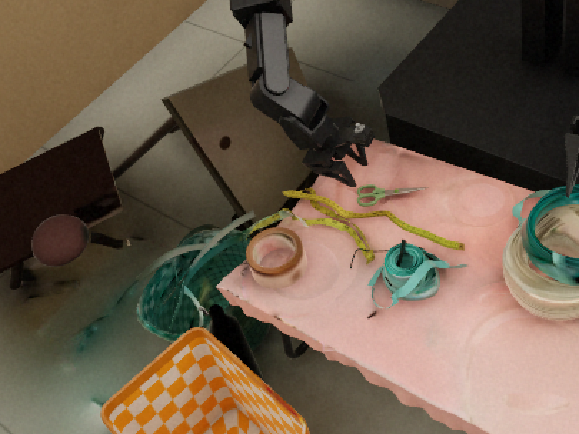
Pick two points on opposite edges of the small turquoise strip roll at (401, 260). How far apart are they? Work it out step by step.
Actual size ≈ 11.7 cm
Edges: (367, 285), (421, 247)
Size in pixels = √((421 − 367)² + (285 − 247)²) = 66 px
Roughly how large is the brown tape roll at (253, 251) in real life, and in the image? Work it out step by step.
Actual size ≈ 10.9 cm
Edges: (266, 230), (287, 286)
Size in pixels = √((287 − 266)² + (286 − 230)²) = 60 px
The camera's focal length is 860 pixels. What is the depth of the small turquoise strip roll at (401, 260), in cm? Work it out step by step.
Distance from the camera = focal length × actual size ÷ size in pixels = 860 × 11.7 ÷ 66 = 152.5 cm
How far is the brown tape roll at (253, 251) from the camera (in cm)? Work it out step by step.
Distance from the camera = focal length × actual size ÷ size in pixels = 860 × 10.9 ÷ 60 = 156.2 cm
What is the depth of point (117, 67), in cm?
251.1
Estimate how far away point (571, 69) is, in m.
1.753
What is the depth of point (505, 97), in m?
1.764
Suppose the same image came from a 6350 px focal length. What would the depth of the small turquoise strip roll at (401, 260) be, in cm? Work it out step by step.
Distance from the camera = focal length × actual size ÷ size in pixels = 6350 × 11.7 ÷ 66 = 1125.7 cm
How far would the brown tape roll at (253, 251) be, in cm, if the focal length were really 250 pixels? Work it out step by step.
Distance from the camera = focal length × actual size ÷ size in pixels = 250 × 10.9 ÷ 60 = 45.4 cm
